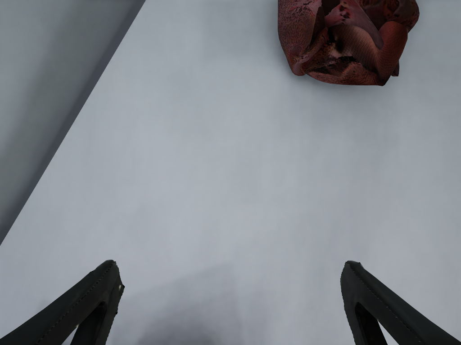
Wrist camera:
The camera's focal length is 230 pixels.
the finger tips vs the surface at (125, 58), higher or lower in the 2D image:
Lower
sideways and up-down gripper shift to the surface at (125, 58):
Left by 0.132 metres; up by 0.059 metres
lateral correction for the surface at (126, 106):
Left
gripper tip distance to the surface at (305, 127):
0.221 metres
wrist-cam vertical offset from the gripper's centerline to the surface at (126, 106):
Up by 0.007 metres
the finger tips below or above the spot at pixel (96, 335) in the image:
Above
